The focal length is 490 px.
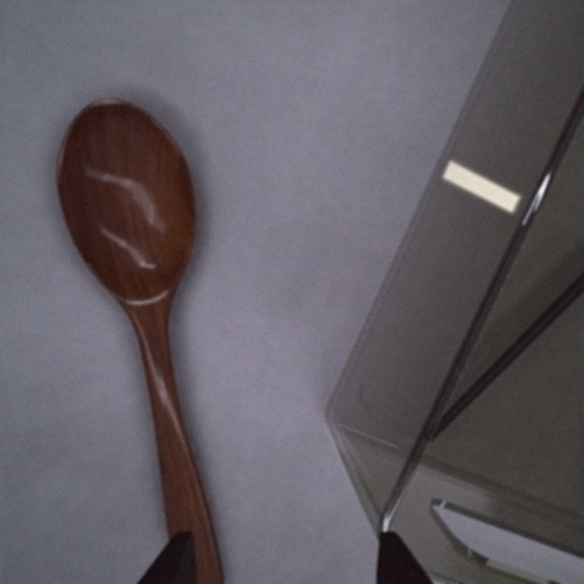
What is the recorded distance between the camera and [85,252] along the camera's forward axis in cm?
16.2

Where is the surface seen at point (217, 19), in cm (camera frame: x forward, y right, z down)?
(16.9, -2.5, -9.3)

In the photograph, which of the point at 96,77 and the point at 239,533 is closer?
the point at 96,77

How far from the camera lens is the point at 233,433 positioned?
189mm

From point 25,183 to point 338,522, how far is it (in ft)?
0.567

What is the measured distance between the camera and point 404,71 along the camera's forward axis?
0.180m

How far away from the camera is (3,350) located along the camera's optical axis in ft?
0.568

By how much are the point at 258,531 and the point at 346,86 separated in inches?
6.82

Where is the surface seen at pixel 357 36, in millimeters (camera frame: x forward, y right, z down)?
(176, 23, -91)

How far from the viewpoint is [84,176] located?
0.159m

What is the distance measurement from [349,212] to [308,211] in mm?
16

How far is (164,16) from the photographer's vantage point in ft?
0.545

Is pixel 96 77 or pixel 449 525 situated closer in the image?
pixel 96 77

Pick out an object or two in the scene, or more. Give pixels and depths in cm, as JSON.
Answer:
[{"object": "brown wooden spoon", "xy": [141, 216], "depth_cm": 17.0}, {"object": "black chopstick", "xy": [453, 412], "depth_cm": 18.0}]

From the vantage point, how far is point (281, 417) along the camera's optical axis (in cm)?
19.1

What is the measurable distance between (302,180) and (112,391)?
4.08 inches

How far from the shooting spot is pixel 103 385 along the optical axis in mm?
180

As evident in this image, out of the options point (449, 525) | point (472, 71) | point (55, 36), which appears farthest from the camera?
point (449, 525)
